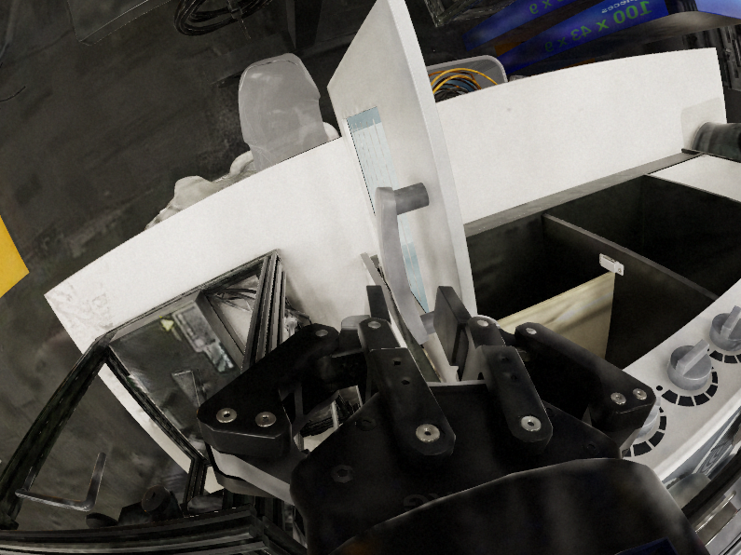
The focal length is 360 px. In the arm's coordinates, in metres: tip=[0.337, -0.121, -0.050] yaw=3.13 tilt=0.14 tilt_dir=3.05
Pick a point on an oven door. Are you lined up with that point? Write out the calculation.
Oven door: at (407, 136)
Where the gripper would land: (395, 283)
Error right in the image ≈ 0.005 m
Error up in the image ≈ 0.078 m
Image right, in the arm's axes = (cos(yaw), sin(yaw)) = (cos(3.13), sin(3.13)) = (-1.000, 0.012)
Image up, in the arm's axes = (-sin(yaw), cos(yaw)) = (-0.012, -1.000)
Move = error right * image right + error up * image up = 0.005 * (-1.000, 0.012) + 0.078 * (-0.012, -1.000) = (-0.006, -0.078) m
New position = tip + move = (0.337, -0.121) + (-0.006, -0.078) = (0.331, -0.199) m
Distance to move = sqrt((-0.006)^2 + (-0.078)^2) = 0.078 m
Lined up (within 0.02 m)? 0.078 >= 0.02, so no
